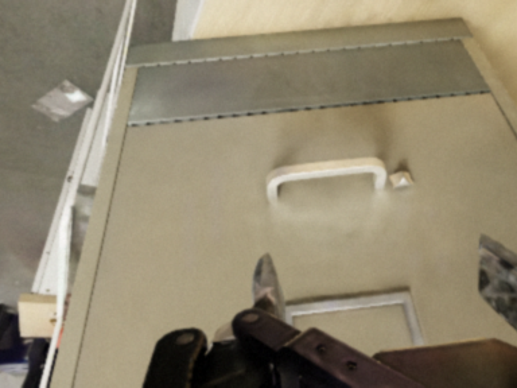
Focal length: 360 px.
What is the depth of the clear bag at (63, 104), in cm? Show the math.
Actual size ≈ 12.9 cm
Edge pixels: (53, 89), (70, 114)
Size in pixels = √((70 - 53)² + (114 - 89)²) = 30 px
Depth = focal length · actual size / size in pixels = 360 · 12.9 / 30 = 154.8 cm
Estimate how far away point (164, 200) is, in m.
0.293
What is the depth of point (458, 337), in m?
0.231
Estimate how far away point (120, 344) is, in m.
0.234
